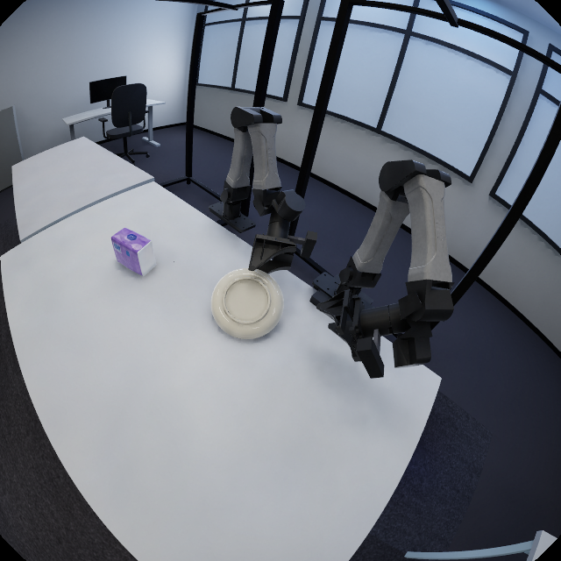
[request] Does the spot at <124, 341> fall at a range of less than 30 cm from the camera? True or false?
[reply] false
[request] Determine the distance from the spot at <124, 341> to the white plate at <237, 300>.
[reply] ~30.0 cm
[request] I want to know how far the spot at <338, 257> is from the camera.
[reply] ~215.7 cm
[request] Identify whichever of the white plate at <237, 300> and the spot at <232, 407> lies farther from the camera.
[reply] the white plate at <237, 300>
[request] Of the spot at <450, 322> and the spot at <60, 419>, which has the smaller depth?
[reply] the spot at <60, 419>
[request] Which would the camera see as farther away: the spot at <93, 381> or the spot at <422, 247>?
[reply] the spot at <93, 381>
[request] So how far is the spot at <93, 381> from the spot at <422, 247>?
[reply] ~70.9 cm
